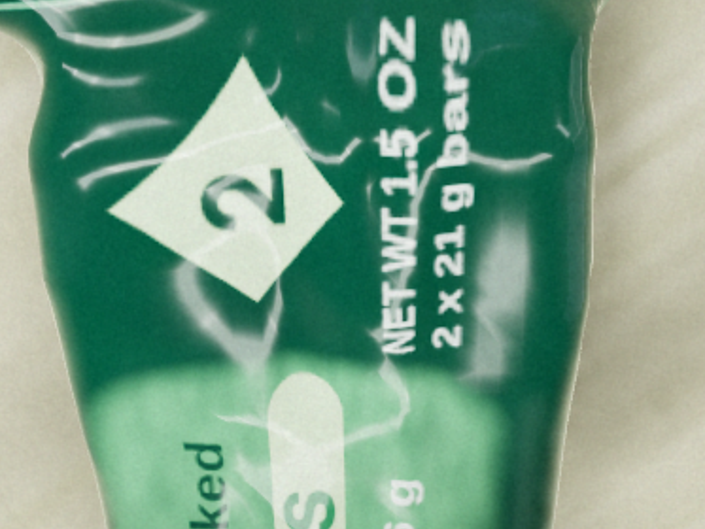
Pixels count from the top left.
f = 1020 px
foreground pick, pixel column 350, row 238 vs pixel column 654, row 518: pixel column 350, row 238
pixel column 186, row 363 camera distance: 3 in
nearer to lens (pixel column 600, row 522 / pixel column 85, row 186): pixel column 85, row 186
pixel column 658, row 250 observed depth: 4 in
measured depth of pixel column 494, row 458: 3 in
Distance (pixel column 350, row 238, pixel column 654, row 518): 3 in
